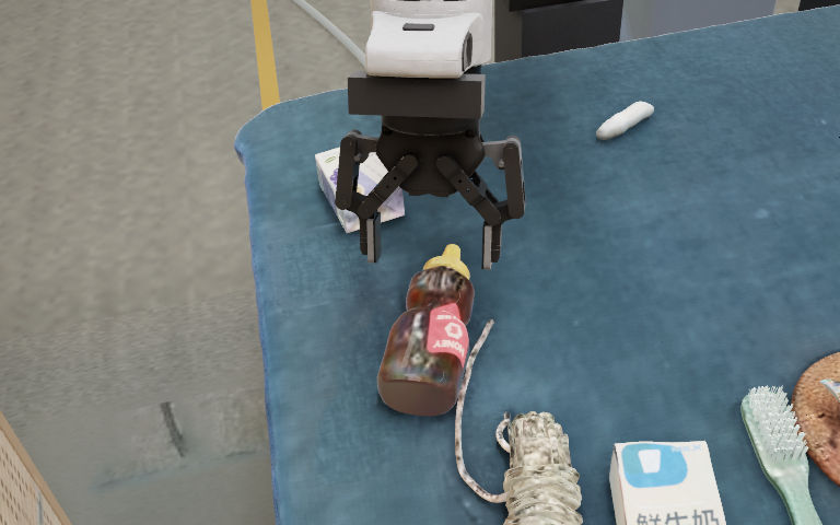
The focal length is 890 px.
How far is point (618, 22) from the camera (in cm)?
121.2
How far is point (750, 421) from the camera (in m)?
0.678
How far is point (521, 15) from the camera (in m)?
1.180
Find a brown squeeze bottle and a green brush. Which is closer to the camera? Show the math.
Brown squeeze bottle: pixel (429, 321), depth ≈ 71.8 cm
Green brush: pixel (783, 475), depth ≈ 64.3 cm
Compare the depths: 64.3 < 71.8
Answer: green brush
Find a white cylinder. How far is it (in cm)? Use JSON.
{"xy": [634, 116], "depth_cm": 96.4}
